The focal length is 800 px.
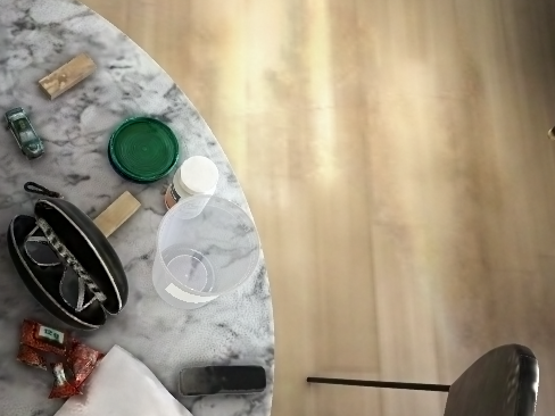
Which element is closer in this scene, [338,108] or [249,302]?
[249,302]

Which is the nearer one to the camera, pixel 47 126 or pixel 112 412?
pixel 112 412

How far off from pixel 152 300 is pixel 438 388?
657 millimetres

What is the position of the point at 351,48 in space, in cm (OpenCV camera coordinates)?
(19.6, -42.0, 212.3)

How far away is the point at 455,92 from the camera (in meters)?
2.17

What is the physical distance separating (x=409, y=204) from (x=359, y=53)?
0.42 metres

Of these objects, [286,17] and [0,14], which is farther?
[286,17]

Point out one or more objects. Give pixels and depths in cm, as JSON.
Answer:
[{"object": "red wrapped sweet", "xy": [58, 372], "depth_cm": 90.1}, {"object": "wooden block", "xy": [124, 201], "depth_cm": 99.9}, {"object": "dark grey chair", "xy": [473, 405], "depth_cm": 120.7}, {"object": "small green toy car", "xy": [23, 136], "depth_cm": 98.6}, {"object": "clear plastic cup", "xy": [190, 252], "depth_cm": 101.5}, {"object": "black case", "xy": [113, 279], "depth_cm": 90.6}]

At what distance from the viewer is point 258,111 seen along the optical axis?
197.8 centimetres

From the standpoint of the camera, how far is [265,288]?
1033 millimetres

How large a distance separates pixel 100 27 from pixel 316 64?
1.05 metres

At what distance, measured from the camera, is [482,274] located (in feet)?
6.59

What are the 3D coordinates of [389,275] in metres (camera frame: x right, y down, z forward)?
(0.267, 0.161, 1.933)

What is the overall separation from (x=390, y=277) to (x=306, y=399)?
364 mm

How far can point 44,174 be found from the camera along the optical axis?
1.00 meters

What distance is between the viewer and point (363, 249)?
1.94 meters

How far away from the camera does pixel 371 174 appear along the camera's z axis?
2.01 metres

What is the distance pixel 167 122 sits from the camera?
1070mm
